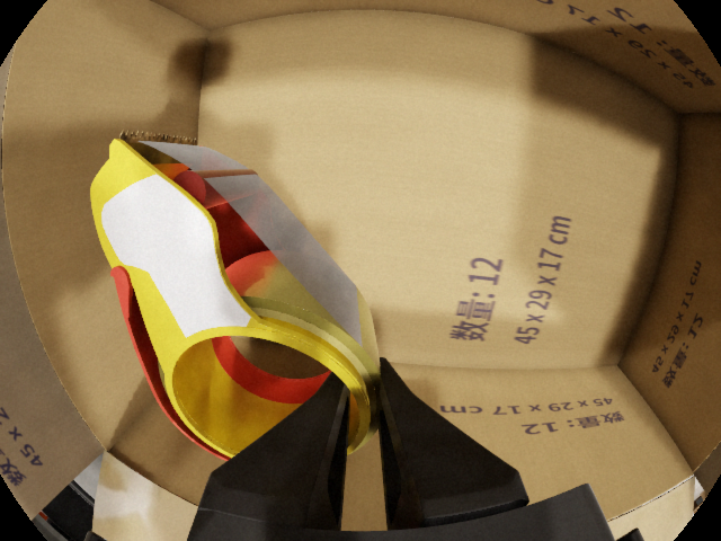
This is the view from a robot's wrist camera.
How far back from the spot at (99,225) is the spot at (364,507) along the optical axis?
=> By about 56 mm.
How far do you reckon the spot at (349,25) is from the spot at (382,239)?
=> Estimated: 164 mm.
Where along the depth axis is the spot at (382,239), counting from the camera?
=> 205 mm or so.
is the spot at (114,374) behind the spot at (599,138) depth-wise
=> No.
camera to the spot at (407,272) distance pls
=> Looks like 211 mm.
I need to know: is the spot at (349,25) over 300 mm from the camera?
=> No.
